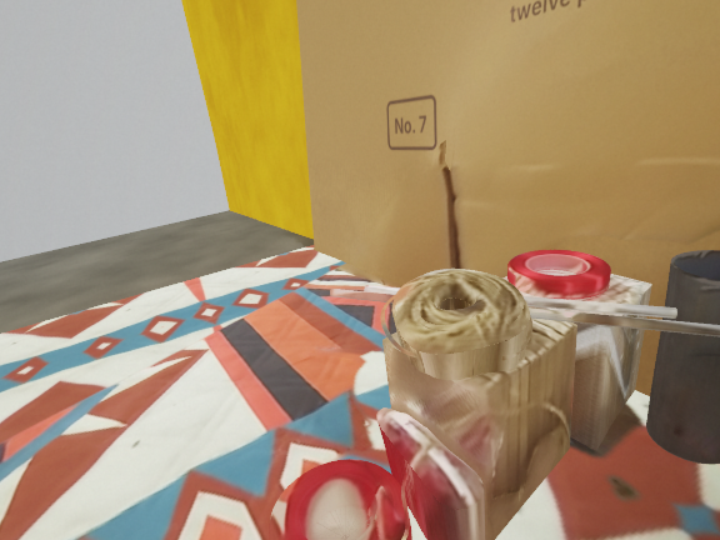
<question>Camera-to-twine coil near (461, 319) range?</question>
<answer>23.2 cm</answer>
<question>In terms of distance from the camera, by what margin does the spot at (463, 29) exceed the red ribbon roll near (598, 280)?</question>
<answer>13.8 cm</answer>
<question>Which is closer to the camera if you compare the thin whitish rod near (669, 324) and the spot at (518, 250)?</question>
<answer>the thin whitish rod near (669, 324)</answer>
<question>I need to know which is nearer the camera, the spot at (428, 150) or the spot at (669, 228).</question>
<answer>the spot at (669, 228)</answer>
